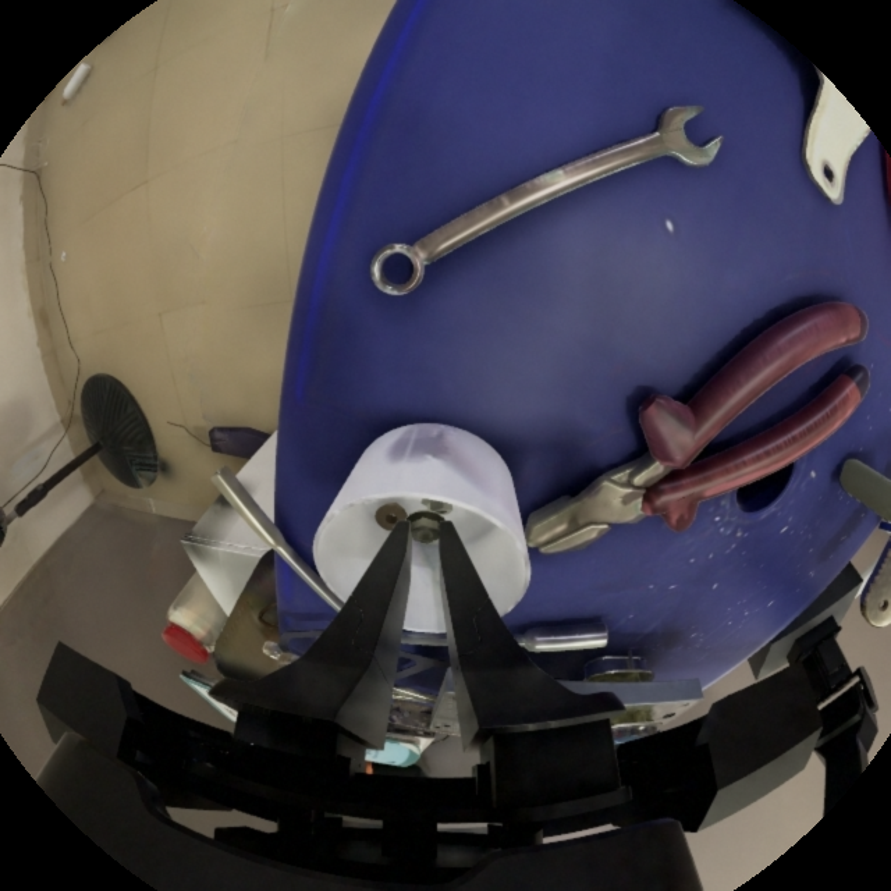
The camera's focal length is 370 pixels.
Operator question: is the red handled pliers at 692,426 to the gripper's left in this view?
No
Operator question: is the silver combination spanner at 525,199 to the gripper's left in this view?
No
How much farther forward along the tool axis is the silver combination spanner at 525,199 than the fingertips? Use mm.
~31 mm
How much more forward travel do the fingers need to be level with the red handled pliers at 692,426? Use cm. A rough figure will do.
~1 cm
